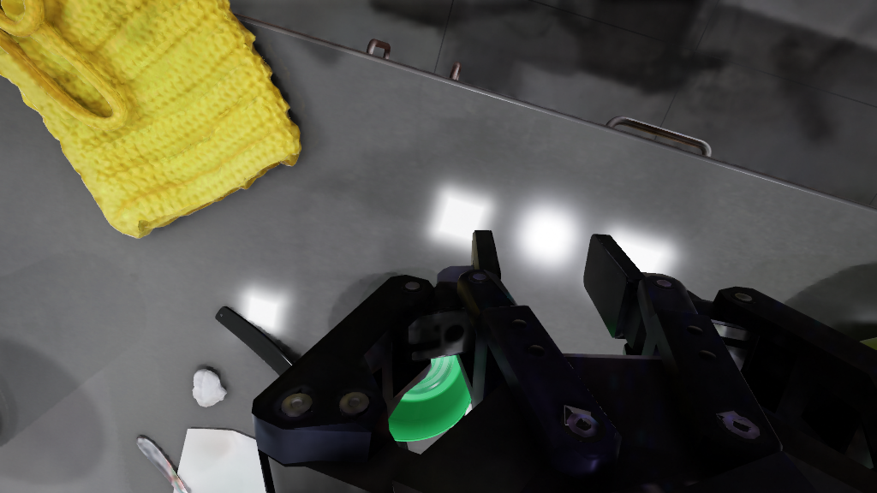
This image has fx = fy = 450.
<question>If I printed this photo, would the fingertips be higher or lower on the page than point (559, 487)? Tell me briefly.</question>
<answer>In the photo, the fingertips appear higher than point (559, 487).</answer>
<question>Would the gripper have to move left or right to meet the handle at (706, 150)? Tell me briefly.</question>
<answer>The handle at (706, 150) lies to the gripper's right.</answer>
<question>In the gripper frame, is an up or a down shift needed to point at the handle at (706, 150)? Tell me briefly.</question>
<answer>It's down in the gripper's frame.</answer>
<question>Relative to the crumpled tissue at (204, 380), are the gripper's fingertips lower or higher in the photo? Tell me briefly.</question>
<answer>In the photo, the gripper's fingertips appear higher than the crumpled tissue at (204, 380).</answer>
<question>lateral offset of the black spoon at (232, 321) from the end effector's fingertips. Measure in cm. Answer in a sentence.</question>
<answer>The TCP must translate sideways to align with the black spoon at (232, 321), by 22.8 centimetres to the left.</answer>
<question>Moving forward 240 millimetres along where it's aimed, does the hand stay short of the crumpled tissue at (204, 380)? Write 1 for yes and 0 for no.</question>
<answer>0</answer>
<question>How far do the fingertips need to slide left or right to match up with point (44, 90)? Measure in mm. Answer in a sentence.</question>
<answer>In the left-right direction, point (44, 90) is displaced from the claw by 309 millimetres to the left.</answer>
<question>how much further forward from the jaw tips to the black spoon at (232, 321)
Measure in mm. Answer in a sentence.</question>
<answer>Projected onto the approach axis, the distance from the fingertips to the black spoon at (232, 321) comes to 179 millimetres.</answer>
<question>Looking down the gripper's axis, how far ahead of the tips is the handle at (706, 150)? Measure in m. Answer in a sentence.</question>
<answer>Measured along the approach axis, the fingertips are short of the handle at (706, 150) by 0.268 metres.</answer>
